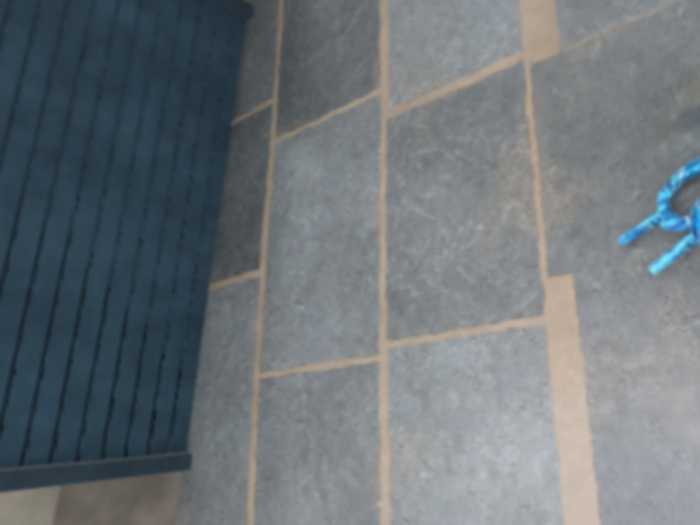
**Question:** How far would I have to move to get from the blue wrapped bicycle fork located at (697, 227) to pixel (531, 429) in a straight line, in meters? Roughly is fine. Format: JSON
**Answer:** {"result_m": 0.7}

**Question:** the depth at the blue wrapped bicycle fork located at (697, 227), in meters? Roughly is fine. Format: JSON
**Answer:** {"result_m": 1.0}

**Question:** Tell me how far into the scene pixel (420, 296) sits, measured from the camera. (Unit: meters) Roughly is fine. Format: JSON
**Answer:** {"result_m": 1.8}

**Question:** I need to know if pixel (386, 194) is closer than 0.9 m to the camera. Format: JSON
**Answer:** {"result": false}

